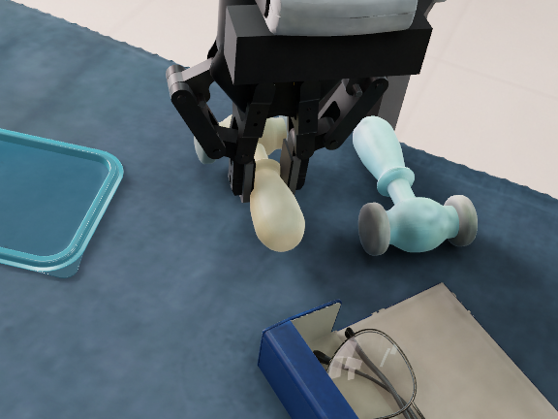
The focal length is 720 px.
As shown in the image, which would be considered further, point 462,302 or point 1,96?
point 1,96

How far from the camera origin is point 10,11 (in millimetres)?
646

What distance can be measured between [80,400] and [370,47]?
0.796ft

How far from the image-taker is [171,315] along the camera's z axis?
438mm

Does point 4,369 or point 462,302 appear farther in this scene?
point 462,302

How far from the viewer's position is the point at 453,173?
55.6 centimetres

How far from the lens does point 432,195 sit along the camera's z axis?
1.758 ft

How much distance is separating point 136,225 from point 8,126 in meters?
0.141

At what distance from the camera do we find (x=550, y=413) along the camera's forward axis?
0.417 metres

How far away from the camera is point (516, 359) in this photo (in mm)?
443

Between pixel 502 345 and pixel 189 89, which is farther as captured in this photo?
pixel 502 345

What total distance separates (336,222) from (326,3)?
0.770 ft

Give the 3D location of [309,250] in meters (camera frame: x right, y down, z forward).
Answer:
(0.021, 0.028, 0.486)

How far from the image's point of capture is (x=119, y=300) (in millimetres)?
442

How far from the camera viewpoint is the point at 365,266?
482 mm

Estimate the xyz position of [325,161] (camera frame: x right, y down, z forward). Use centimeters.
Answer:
(3.5, -3.7, 55.0)

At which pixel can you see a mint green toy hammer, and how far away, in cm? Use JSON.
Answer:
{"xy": [383, 161], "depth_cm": 51.7}

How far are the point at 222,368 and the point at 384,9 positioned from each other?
224 millimetres
